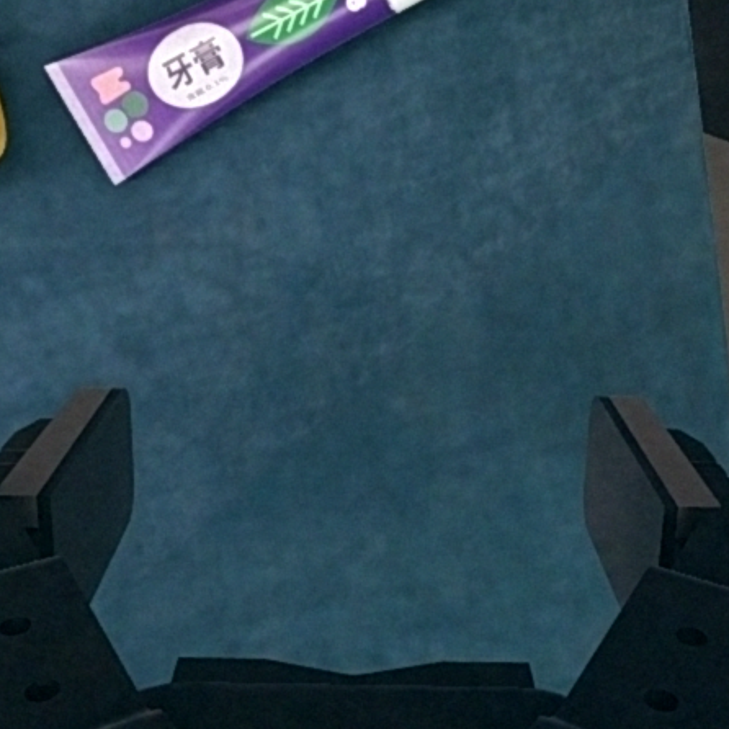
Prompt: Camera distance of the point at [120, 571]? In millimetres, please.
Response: 458

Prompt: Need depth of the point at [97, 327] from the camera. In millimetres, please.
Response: 417

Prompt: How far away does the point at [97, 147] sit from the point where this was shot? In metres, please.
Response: 0.382

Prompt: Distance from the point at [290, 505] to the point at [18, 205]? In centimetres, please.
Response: 17.4

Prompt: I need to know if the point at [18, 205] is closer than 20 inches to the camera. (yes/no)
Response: yes

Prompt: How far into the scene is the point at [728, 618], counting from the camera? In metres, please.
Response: 0.085

